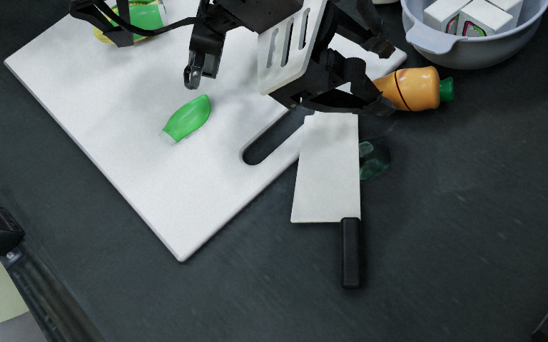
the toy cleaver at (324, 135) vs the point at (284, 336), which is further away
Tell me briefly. That would be the toy cleaver at (324, 135).
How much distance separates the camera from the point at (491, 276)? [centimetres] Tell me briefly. The depth is 34.7 centimeters.
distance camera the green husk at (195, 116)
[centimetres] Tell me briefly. That's 45.9 centimeters.
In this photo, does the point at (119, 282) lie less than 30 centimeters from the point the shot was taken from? no
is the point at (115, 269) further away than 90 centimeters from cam no
